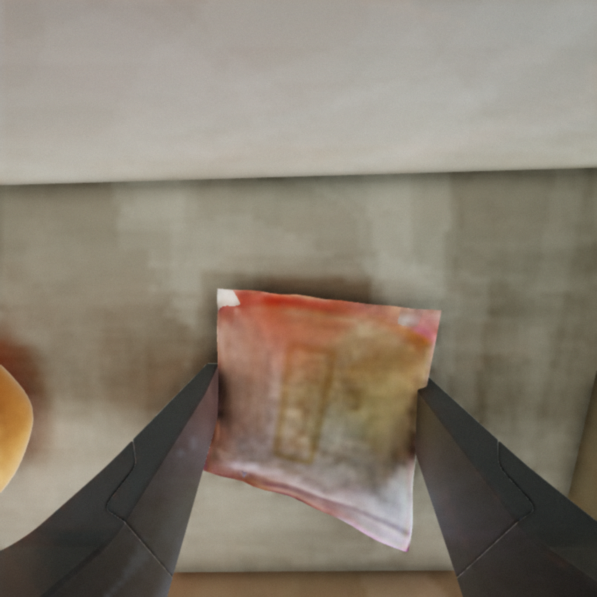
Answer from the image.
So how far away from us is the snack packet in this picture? About 8.8 cm
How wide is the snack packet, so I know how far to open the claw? About 6.5 cm
